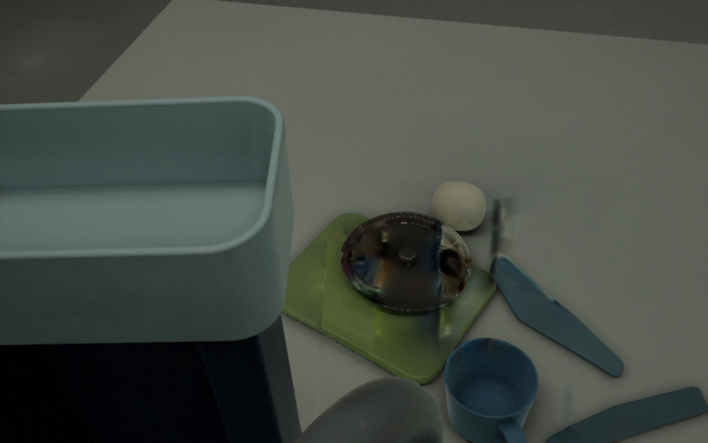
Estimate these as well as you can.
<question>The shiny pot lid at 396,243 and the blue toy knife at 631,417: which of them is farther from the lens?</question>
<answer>shiny pot lid</answer>
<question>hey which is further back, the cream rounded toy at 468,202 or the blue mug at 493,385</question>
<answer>cream rounded toy</answer>
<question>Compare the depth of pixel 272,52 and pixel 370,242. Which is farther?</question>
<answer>pixel 272,52</answer>
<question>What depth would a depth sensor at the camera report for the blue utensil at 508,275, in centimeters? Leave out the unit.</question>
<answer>53.3</answer>
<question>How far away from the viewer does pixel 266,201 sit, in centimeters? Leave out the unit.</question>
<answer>14.3</answer>
